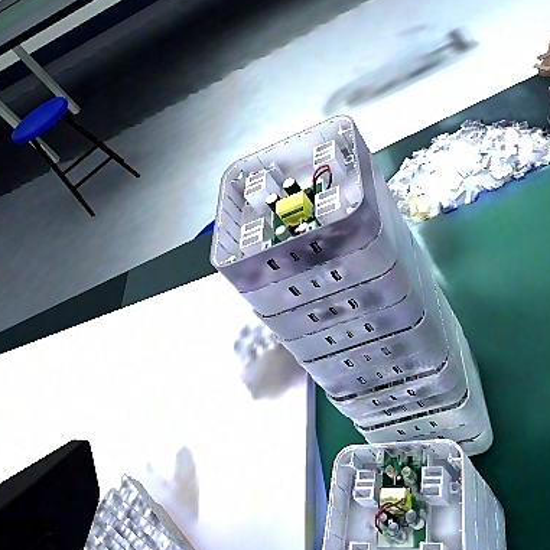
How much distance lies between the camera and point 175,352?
709 millimetres

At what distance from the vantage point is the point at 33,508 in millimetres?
96

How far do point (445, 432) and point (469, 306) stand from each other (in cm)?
15.0

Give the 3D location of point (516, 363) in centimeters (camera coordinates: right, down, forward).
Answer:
(20.8, 7.6, 49.0)

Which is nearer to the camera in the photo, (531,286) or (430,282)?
(430,282)

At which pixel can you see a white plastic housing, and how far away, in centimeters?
[352,266], 31.2 centimeters

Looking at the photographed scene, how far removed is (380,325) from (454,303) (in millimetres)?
239

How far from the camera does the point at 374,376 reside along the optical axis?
15.33 inches

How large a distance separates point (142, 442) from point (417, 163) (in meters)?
0.439

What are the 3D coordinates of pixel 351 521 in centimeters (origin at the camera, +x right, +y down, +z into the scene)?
(5.4, 16.7, 41.2)

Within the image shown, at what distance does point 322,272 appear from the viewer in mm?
315

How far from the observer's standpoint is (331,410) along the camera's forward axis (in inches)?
22.30

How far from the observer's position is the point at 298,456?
535mm

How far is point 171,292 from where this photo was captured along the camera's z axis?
78.8 centimetres

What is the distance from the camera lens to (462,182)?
63.7cm

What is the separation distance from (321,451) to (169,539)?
144 millimetres

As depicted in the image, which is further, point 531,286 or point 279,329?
point 531,286

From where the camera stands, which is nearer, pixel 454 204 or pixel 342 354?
pixel 342 354
